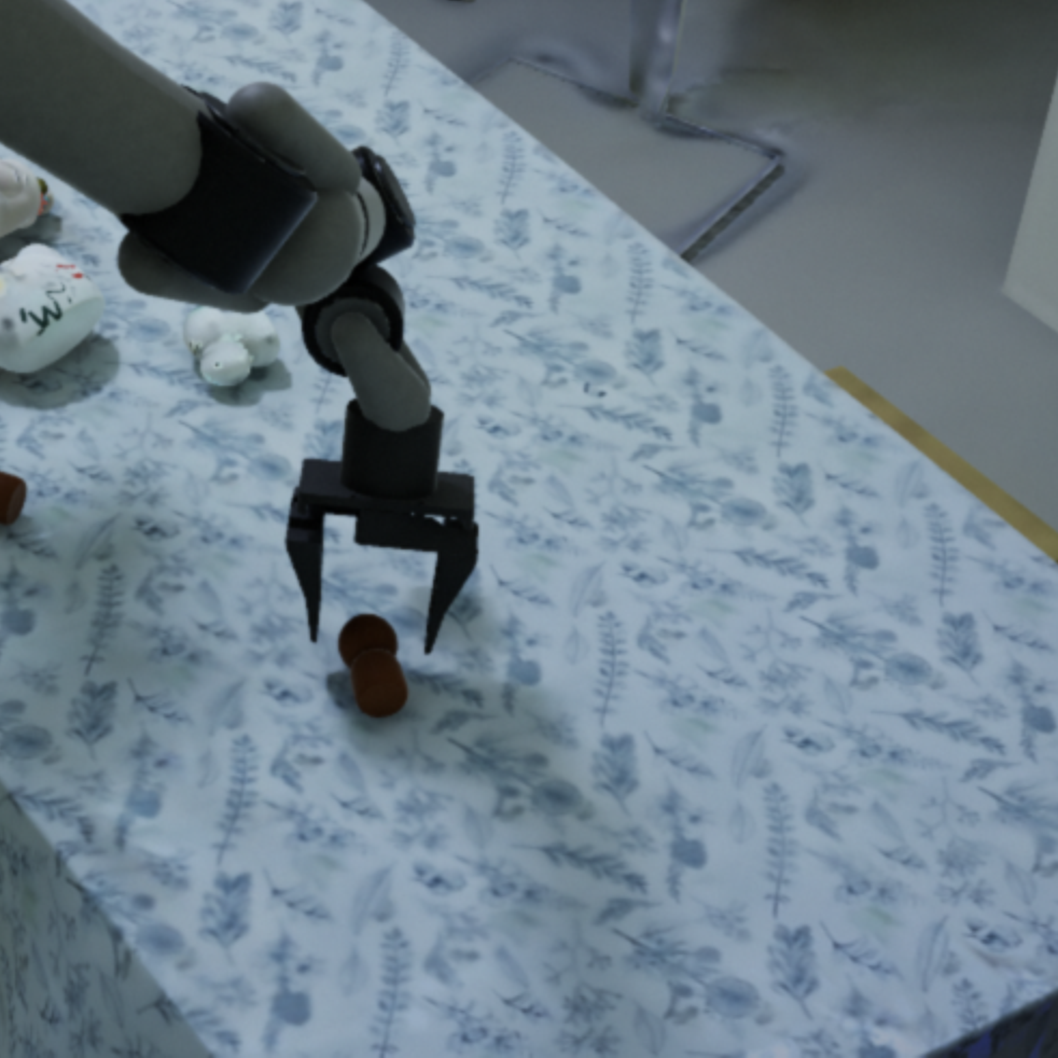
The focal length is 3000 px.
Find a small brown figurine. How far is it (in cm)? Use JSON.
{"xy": [373, 641], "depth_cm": 176.6}
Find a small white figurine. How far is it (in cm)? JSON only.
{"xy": [244, 345], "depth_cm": 200.9}
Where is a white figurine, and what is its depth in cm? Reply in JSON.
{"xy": [16, 298], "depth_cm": 198.4}
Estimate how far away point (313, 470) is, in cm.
175.8
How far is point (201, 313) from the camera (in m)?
2.018
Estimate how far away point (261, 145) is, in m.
1.396
